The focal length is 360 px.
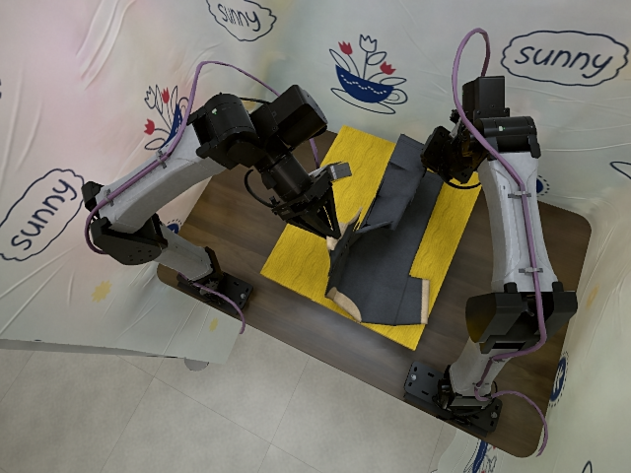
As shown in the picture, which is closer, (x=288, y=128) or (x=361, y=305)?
(x=288, y=128)

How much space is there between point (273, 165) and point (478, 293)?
0.638 metres

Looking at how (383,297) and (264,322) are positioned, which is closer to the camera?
(383,297)

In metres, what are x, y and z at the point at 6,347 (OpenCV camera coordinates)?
(-0.615, 0.221, 0.717)

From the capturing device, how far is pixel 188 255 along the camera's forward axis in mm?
696

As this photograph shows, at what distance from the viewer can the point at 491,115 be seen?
1.738 ft

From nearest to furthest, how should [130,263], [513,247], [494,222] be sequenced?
[513,247]
[494,222]
[130,263]

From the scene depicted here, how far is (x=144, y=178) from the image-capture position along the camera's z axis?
1.553 ft

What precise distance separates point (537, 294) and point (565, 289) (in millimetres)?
574

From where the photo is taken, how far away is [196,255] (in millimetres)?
732

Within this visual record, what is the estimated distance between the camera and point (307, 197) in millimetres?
507

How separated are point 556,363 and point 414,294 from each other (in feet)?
1.203

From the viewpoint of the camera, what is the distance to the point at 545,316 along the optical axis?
466 mm

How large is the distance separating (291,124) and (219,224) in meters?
0.597

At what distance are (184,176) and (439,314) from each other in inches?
26.81

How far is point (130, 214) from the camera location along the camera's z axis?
1.621ft

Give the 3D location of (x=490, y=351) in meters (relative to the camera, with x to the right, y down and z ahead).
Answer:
(0.252, 0.165, 0.519)

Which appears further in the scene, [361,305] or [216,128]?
[361,305]

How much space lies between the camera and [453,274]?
0.912 meters

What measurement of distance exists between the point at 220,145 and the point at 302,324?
0.577 m

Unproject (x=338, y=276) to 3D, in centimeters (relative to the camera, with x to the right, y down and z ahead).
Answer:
(4.9, 8.4, 75.7)

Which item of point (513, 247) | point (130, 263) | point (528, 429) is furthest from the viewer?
point (528, 429)

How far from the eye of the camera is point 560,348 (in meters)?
0.832
